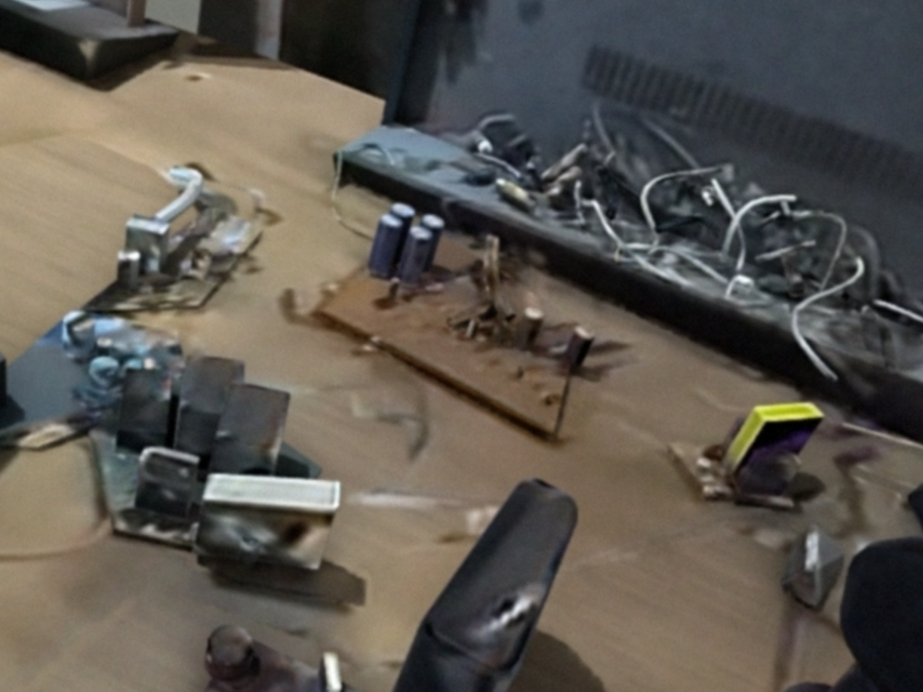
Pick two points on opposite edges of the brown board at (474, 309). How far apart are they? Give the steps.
Actual size ≈ 13.2 cm
Opposite edges: (369, 254), (580, 365)
Size in pixels = √((580 - 369)² + (365 - 254)²) = 238 px
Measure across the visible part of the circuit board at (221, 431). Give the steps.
Actual size ≈ 8.0 cm
Opposite edges: (195, 553), (237, 360)
Size in pixels = √((237 - 195)² + (553 - 360)²) = 198 px
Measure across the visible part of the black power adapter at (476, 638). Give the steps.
Actual size ≈ 3.0 cm
Opposite edges: (426, 612), (521, 663)
Size in pixels = √((521 - 426)² + (663 - 612)²) = 108 px
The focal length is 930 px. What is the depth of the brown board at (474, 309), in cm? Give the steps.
Depth = focal length · actual size / size in pixels = 930 · 13.2 / 238 = 51.6 cm
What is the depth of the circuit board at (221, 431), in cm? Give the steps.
Depth = focal length · actual size / size in pixels = 930 · 8.0 / 198 = 37.6 cm
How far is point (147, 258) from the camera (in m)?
0.483
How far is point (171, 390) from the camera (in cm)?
41.2
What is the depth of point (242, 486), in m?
0.338
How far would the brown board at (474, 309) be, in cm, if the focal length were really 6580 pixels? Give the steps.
Depth = focal length · actual size / size in pixels = 6580 · 13.2 / 238 = 364.9 cm
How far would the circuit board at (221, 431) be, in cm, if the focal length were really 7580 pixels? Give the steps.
Depth = focal length · actual size / size in pixels = 7580 · 8.0 / 198 = 306.3 cm
